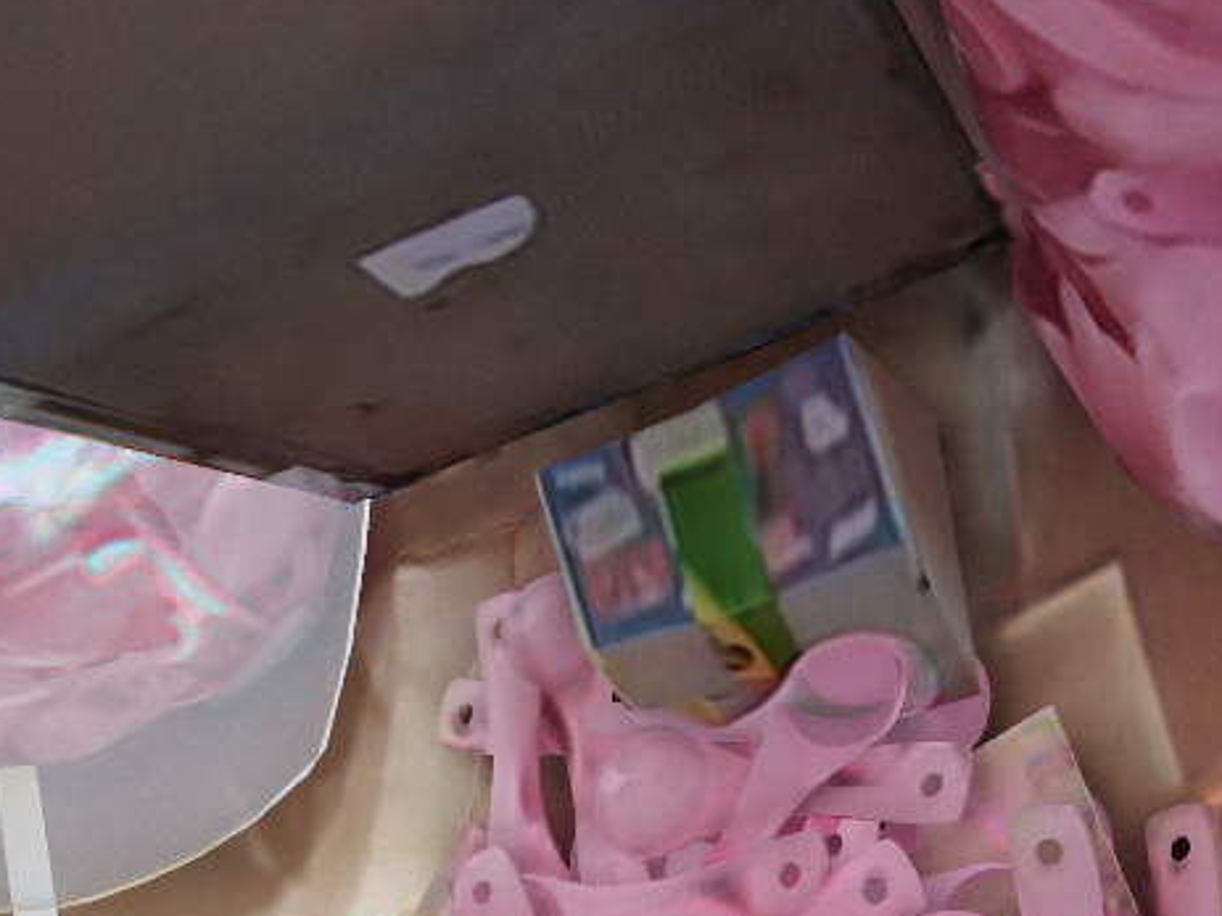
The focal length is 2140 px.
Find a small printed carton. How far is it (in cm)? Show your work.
Position in the image: (843, 526)
Opposite edges: (570, 607), (949, 503)
Size in the image = √((949 - 570)² + (607 - 503)²) = 393 px
True size ≈ 10.2 cm
Depth = focal length · true size / size in the image = 2140 · 10.2 / 393 = 55.5 cm
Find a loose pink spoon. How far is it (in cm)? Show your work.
Position in the image: (658, 777)
Opposite edges: (639, 860), (691, 736)
Size in the image = √((691 - 639)² + (860 - 736)²) = 134 px
True size ≈ 3.6 cm
Depth = focal length · true size / size in the image = 2140 · 3.6 / 134 = 57.5 cm
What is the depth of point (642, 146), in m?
0.448
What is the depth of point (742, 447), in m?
0.531
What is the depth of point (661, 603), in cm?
53.8
